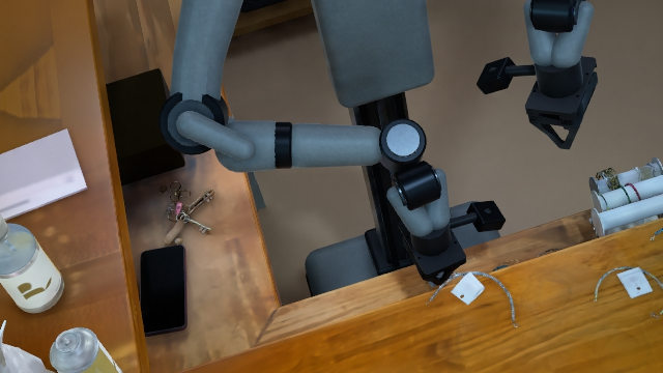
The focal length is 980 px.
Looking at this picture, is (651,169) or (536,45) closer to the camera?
(536,45)

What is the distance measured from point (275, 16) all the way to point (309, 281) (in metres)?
1.047

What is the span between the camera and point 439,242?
4.488 feet

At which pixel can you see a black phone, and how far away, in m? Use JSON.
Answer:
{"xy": [163, 288], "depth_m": 1.587}

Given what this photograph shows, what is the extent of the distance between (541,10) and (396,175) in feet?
0.982

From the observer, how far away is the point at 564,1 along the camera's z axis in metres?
1.165

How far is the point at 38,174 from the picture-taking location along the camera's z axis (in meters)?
1.524

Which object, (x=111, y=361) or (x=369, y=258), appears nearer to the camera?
(x=111, y=361)

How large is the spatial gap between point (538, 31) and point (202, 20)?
16.73 inches

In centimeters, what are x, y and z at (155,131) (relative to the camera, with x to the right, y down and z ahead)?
(-31.1, -9.8, 172.8)

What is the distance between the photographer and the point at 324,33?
1499 mm

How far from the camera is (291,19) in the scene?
3.092 m

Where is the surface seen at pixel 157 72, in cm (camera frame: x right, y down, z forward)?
(-32.4, -21.4, 182.3)

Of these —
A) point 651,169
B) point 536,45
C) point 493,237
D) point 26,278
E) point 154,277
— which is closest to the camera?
point 536,45

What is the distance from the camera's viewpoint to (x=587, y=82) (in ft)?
4.077

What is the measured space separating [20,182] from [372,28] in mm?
598

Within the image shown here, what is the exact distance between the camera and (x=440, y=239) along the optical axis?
1363 millimetres

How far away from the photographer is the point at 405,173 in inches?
52.30
